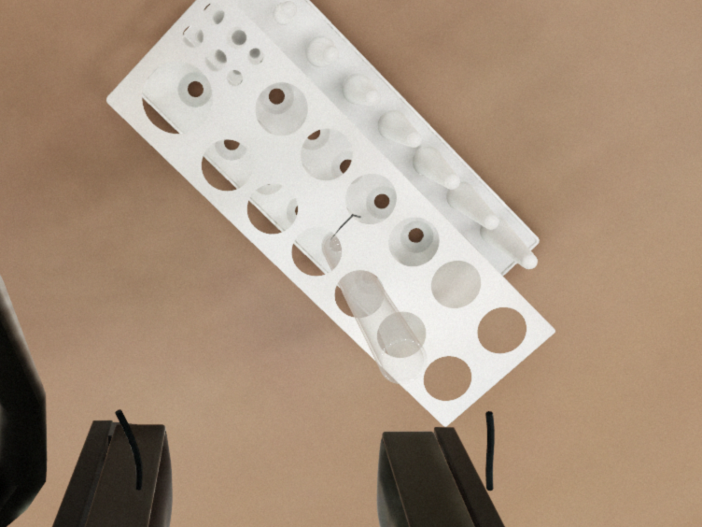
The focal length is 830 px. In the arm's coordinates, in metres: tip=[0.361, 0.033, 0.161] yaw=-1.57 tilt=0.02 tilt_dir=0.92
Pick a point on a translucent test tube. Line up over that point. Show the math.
Translucent test tube: at (388, 351)
Where the gripper would land: (268, 236)
Gap right in the image ≈ 0.049 m
Gap up in the image ≈ -0.035 m
Image right, in the arm's axes = (cos(yaw), sin(yaw)) = (cos(-1.57), sin(-1.57)) = (0.001, -1.000)
Image up, in the arm's axes = (-sin(yaw), cos(yaw)) = (1.000, 0.001)
Move = gap right × image right + gap up × image up = 0.049 × (0.001, -1.000) + (-0.035) × (1.000, 0.001) = (-0.035, -0.049) m
New position = tip + move = (0.361, 0.033) + (-0.035, -0.049) = (0.326, -0.016) m
Distance to move = √((-0.035)² + (-0.049)²) = 0.060 m
Lined up before moving (within 0.02 m)? 0.060 ≥ 0.02, so no
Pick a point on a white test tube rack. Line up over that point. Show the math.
White test tube rack: at (231, 49)
Where the gripper would land: (268, 236)
Gap right in the image ≈ -0.017 m
Gap up in the image ≈ 0.084 m
Image right, in the arm's axes = (cos(yaw), sin(yaw)) = (cos(-1.57), sin(-1.57)) = (0.001, -1.000)
Image up, in the arm's axes = (-sin(yaw), cos(yaw)) = (1.000, 0.001)
Move = gap right × image right + gap up × image up = -0.017 × (0.001, -1.000) + 0.084 × (1.000, 0.001) = (0.084, 0.017) m
New position = tip + move = (0.361, 0.033) + (0.084, 0.017) = (0.445, 0.050) m
Distance to move = √(0.084² + 0.017²) = 0.086 m
Lined up before moving (within 0.02 m)? 0.086 ≥ 0.02, so no
